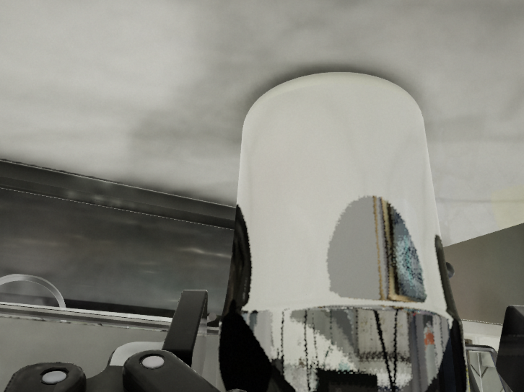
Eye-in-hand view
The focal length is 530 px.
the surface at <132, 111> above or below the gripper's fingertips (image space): above
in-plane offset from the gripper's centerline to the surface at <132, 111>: left 7.0 cm, then up 5.9 cm
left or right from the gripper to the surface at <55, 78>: left
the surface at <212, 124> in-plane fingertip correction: left 4.3 cm, then up 5.4 cm
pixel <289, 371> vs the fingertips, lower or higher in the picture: lower
